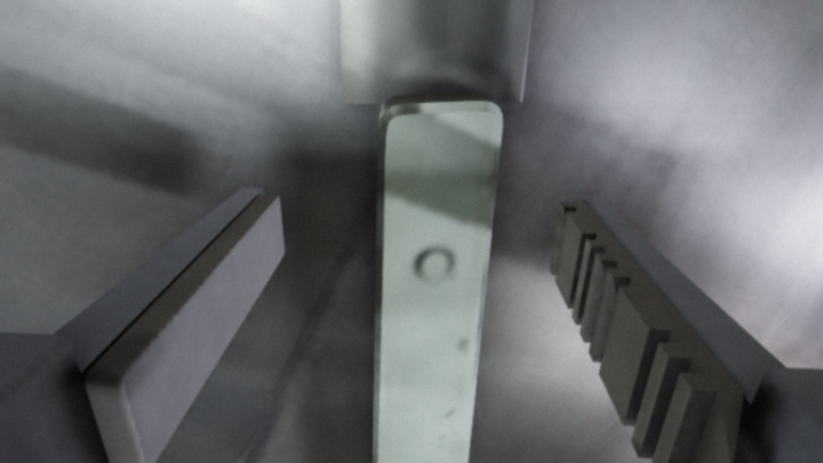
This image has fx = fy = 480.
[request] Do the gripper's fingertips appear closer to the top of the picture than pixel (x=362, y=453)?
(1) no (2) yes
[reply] (2)
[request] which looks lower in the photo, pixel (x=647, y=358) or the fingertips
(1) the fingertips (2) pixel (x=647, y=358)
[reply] (2)
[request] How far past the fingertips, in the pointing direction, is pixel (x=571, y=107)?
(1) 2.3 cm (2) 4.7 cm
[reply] (1)
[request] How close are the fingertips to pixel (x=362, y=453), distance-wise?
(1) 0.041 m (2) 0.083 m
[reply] (2)
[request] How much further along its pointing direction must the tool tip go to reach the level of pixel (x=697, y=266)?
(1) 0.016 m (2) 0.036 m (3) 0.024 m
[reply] (2)
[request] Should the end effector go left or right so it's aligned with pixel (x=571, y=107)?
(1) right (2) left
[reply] (1)
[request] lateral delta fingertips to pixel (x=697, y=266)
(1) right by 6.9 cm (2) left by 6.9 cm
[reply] (1)
